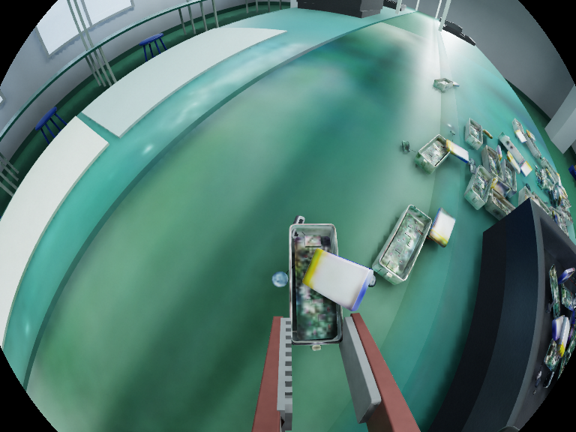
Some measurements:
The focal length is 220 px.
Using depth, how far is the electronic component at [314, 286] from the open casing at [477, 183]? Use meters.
As the crow flies, the electronic component at [314, 286] to the open casing at [477, 183] is 0.217 m.
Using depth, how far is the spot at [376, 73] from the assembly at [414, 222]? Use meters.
As the crow flies, the spot at [376, 73] to the assembly at [414, 222] is 0.294 m.
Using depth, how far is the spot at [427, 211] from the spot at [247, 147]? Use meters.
As the crow flies, the spot at [427, 211] to the spot at [247, 147] is 0.181 m.
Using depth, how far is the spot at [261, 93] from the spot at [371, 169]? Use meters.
As the crow flies, the spot at [261, 93] to the spot at [371, 169] is 0.175 m.
